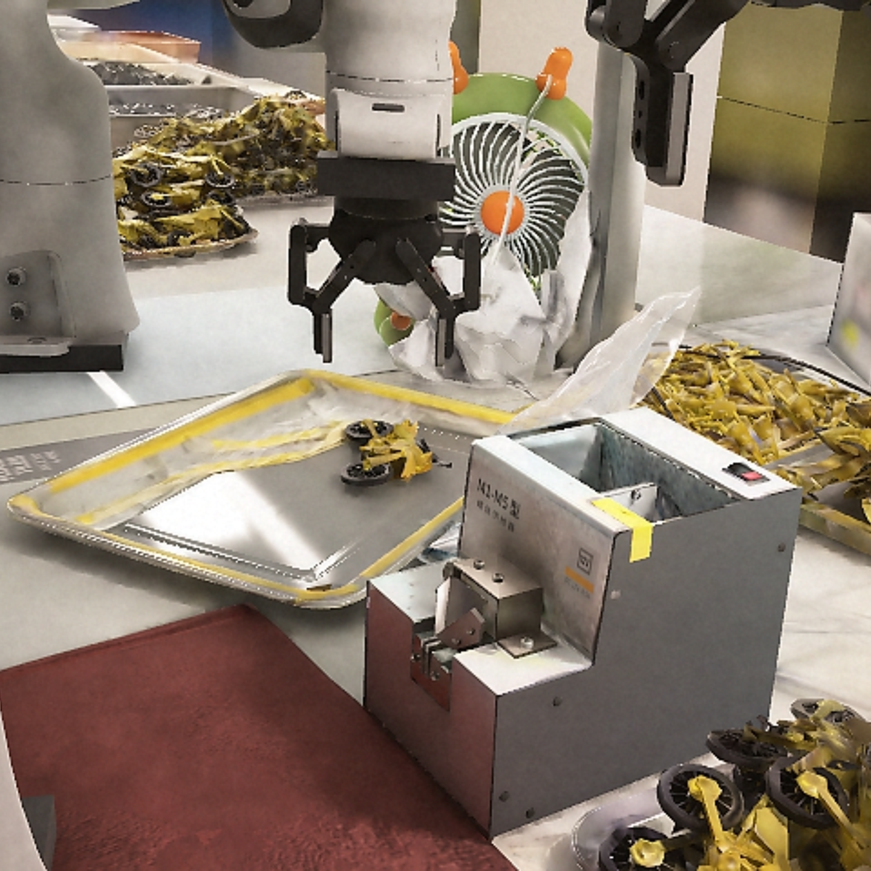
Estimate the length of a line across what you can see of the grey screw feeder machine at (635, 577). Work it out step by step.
Real size ~ 24.0 cm
Edges: (363, 690), (799, 511)
Apparent size = sqrt((799 - 363)**2 + (690 - 511)**2) = 471 px
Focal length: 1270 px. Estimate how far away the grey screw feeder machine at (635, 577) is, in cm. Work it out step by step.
Depth = focal length * real size / apparent size = 1270 * 24.0 / 471 = 64.7 cm
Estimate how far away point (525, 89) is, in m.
1.21
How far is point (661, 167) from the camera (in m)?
0.43
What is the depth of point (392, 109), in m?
0.83
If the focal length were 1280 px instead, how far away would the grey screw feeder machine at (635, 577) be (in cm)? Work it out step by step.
Depth = focal length * real size / apparent size = 1280 * 24.0 / 471 = 65.2 cm
